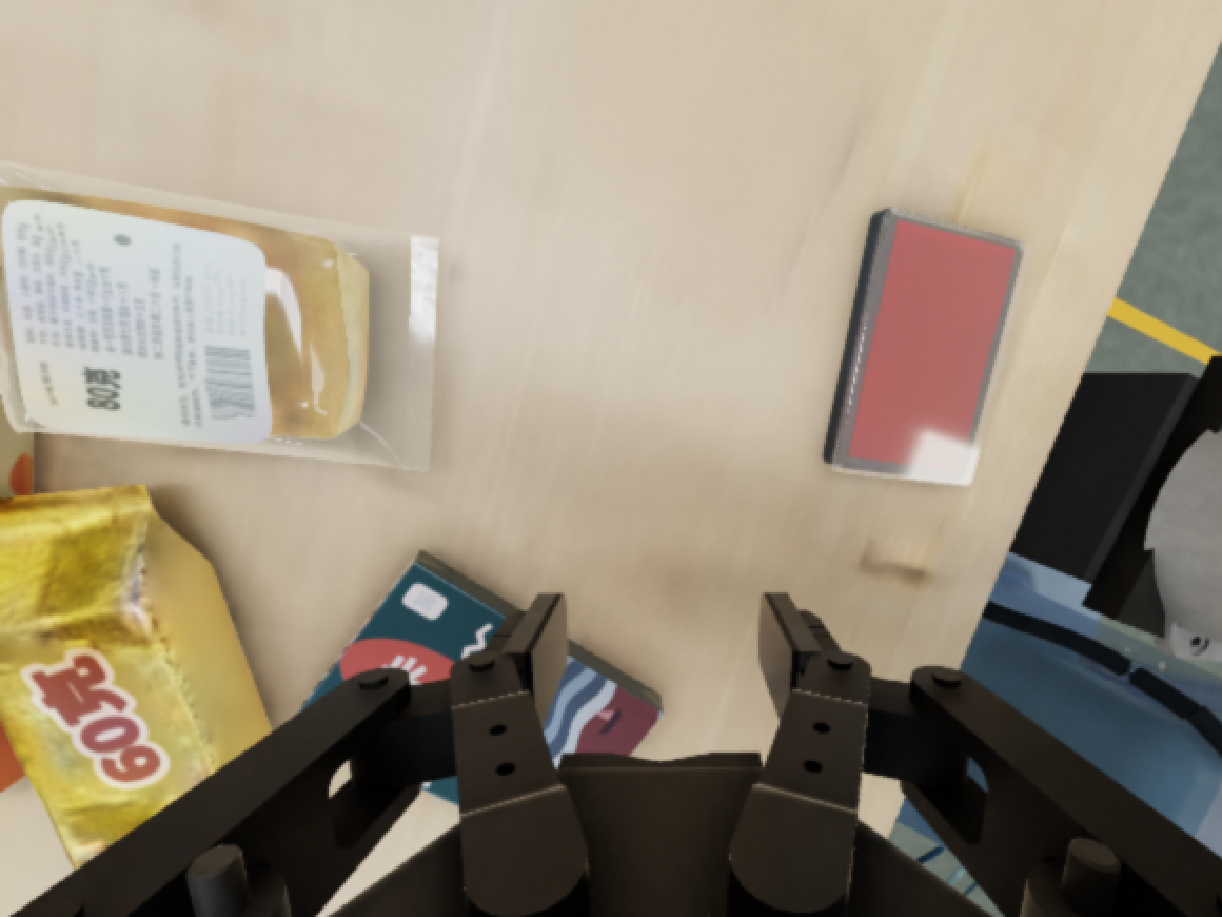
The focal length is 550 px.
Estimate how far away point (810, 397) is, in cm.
28.1
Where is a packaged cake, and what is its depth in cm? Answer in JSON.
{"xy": [226, 355], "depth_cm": 17.9}
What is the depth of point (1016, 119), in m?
0.27
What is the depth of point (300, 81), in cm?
20.7
